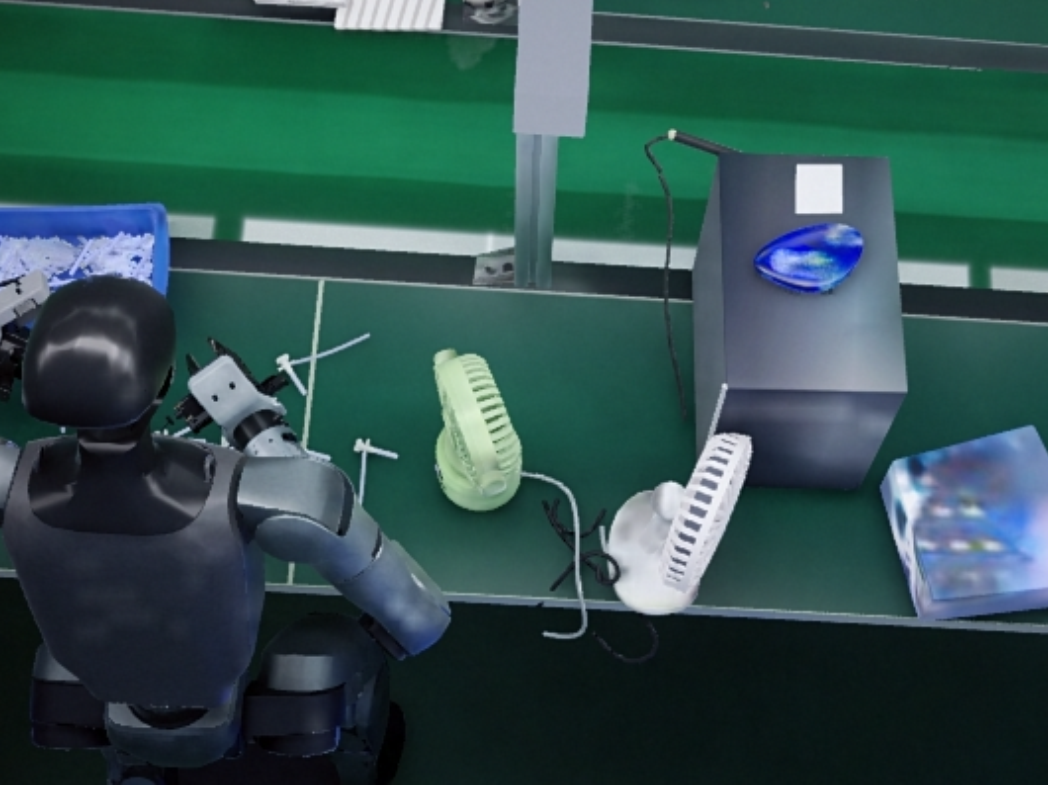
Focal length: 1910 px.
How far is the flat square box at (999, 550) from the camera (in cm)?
197.5
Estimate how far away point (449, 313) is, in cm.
210.2
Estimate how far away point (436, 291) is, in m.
2.113
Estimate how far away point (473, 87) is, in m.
2.238
